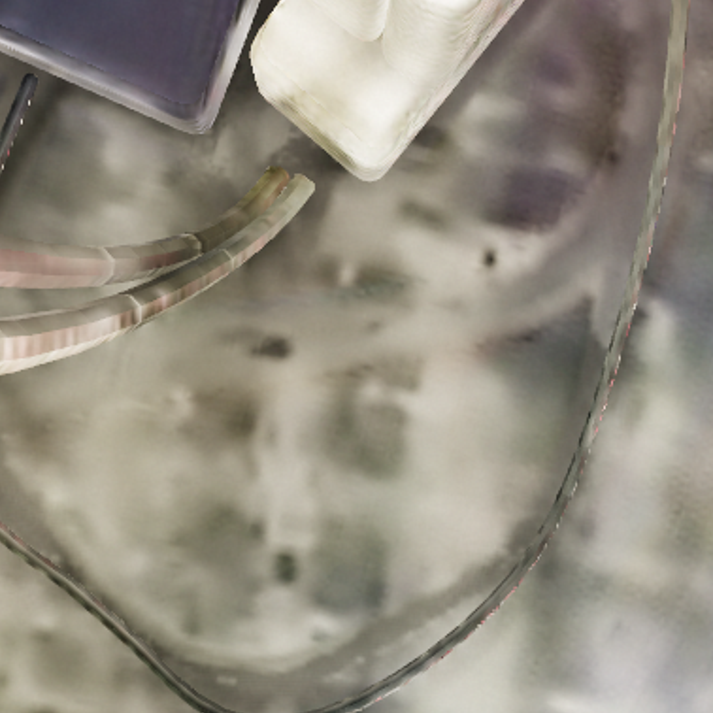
Q1. How far is point (200, 46) from me, looking through this camera? Tell me briefly.
A1. The depth is 21.2 centimetres.

Q2. please estimate depth for point (447, 66)
Tell me briefly.
A2. Estimated at 19.0 centimetres.

Q3. What is the depth value of point (44, 63)? Tell me briefly.
A3. Roughly 21.7 centimetres from the viewpoint.

Q4. In this photo, does point (393, 70) lie less than 10 centimetres from the point the shot was taken from?
A4. No

Q5. Please verify whether the lens is less than 30 centimetres from point (376, 55).
A5. Yes

